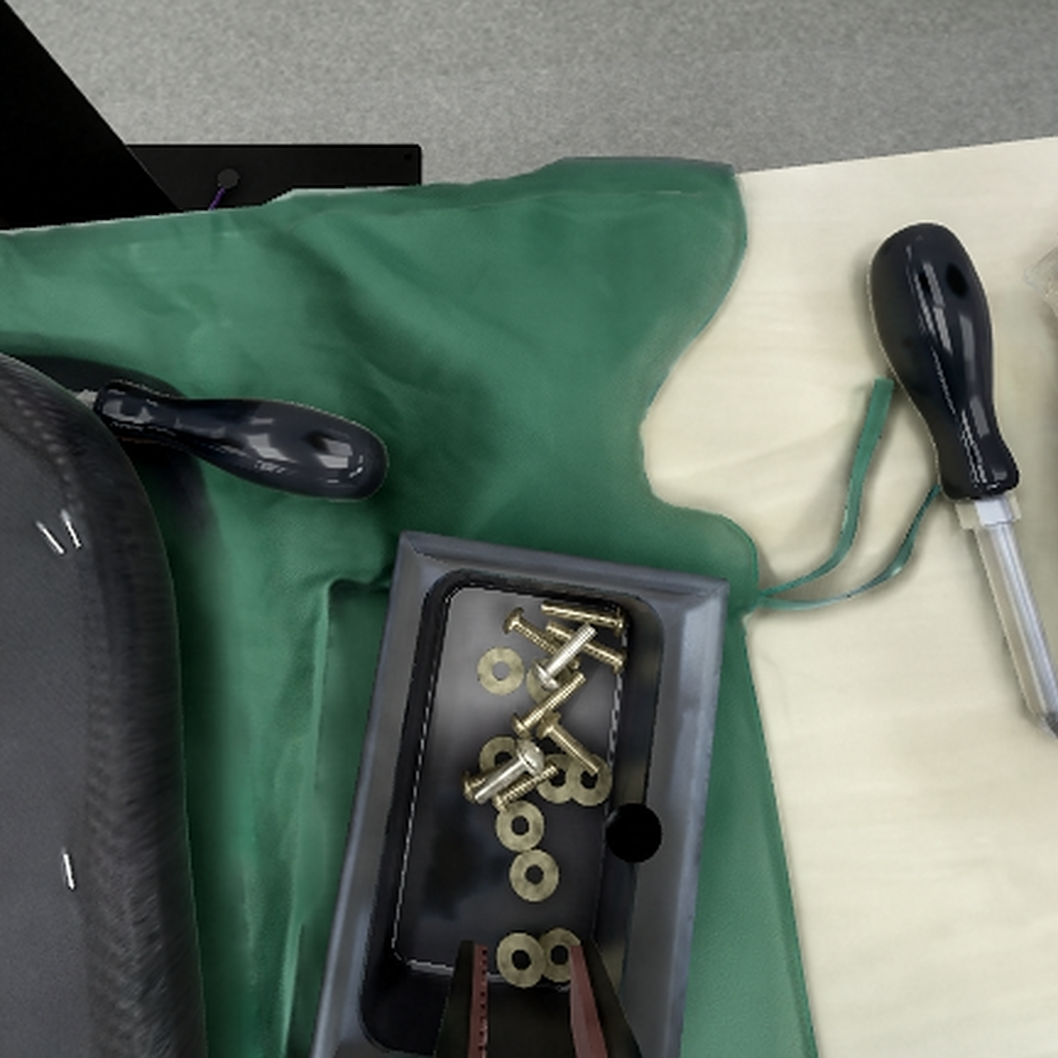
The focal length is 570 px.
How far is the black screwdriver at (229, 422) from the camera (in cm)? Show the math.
Actual size ~ 2.6 cm
Edges: (219, 467), (236, 396)
Apparent size = sqrt((236 - 219)**2 + (467 - 396)**2) = 73 px
Distance from the camera = focal length * actual size / apparent size = 570 * 2.6 / 73 = 20.3 cm
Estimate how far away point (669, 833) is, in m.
0.176
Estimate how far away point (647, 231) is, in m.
0.231
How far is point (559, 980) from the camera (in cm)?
20.2
